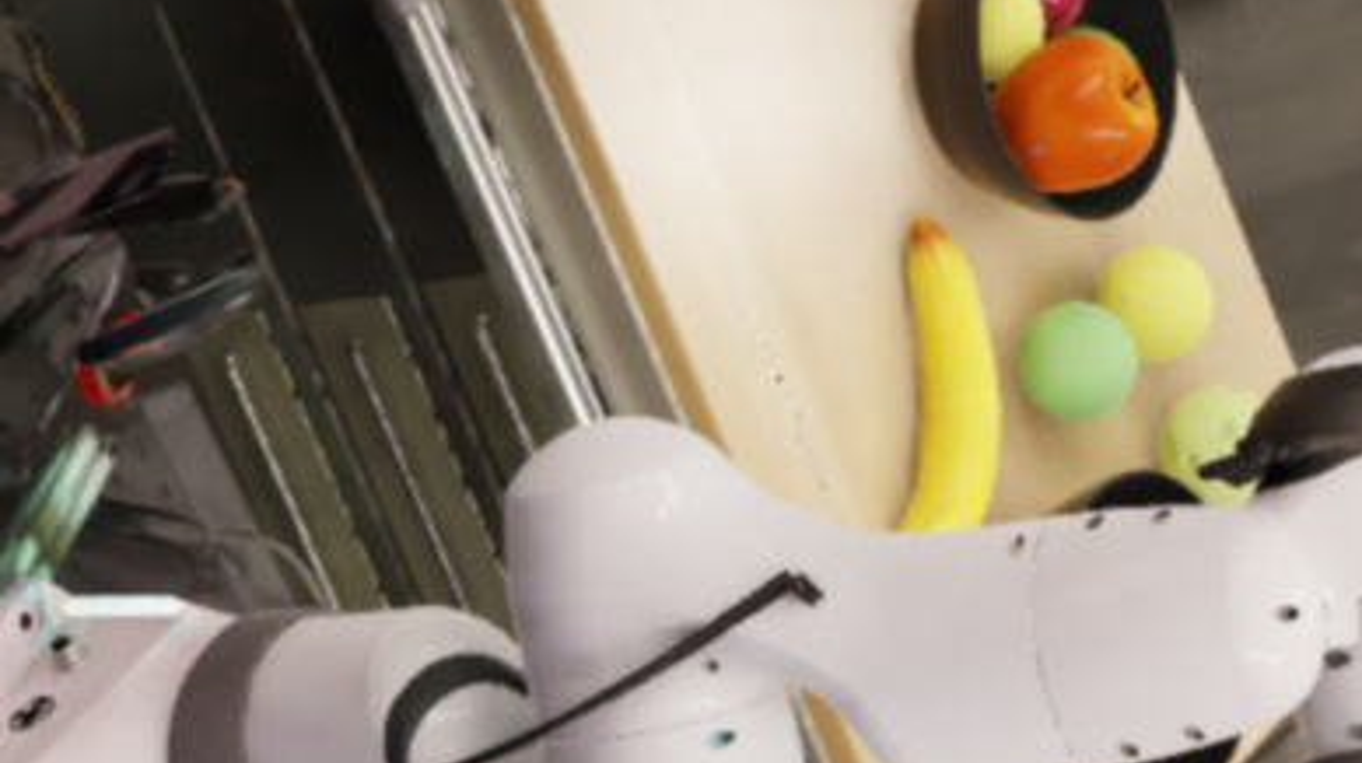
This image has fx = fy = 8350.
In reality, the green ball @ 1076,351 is 6 cm wide.
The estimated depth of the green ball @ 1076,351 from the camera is 422 cm.
